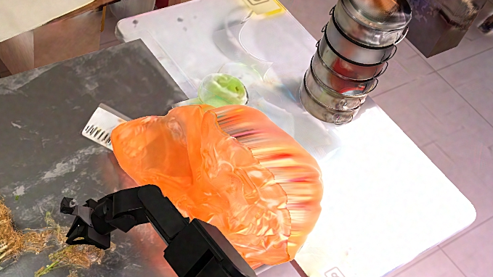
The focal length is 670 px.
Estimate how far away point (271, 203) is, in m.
1.527
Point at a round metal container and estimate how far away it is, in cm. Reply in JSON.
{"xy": [387, 18], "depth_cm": 177.2}
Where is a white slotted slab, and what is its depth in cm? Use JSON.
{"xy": [99, 117], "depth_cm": 174.6}
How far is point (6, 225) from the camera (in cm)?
149.1
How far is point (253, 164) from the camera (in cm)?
152.6
